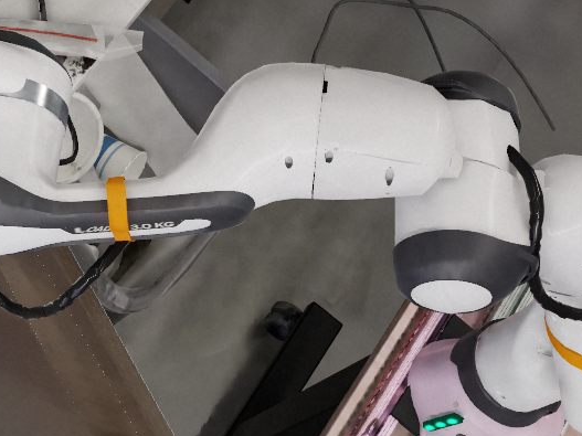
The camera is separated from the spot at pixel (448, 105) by 1.09m.
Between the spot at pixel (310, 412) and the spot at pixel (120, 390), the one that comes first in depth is the spot at pixel (120, 390).
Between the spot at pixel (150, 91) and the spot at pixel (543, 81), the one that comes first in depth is the spot at pixel (150, 91).
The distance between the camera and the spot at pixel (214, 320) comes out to 2.44m.
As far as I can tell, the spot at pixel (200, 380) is 2.39m from the camera.
